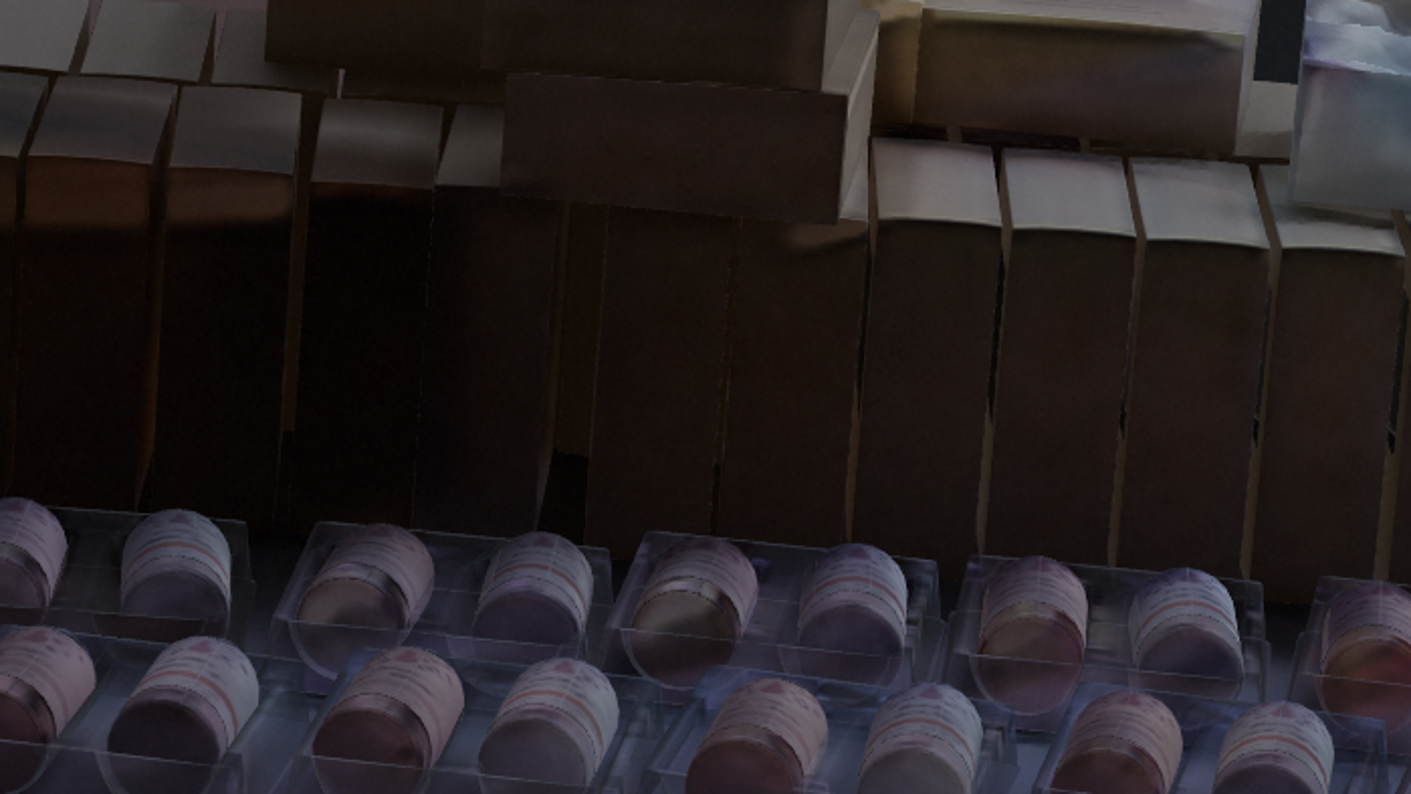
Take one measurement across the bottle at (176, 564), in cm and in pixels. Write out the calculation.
Actual size ≈ 2.8 cm
Opposite edges: (123, 558), (230, 571)
Apparent size = √((230 − 123)² + (571 − 558)²) = 108 px
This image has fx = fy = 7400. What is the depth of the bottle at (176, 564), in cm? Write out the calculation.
Depth = focal length × actual size / apparent size = 7400 × 2.8 / 108 = 191.9 cm
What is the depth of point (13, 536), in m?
1.91
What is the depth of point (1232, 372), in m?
2.01
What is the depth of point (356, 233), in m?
2.00
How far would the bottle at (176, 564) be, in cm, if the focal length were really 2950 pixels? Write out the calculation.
Depth = focal length × actual size / apparent size = 2950 × 2.8 / 108 = 76.5 cm
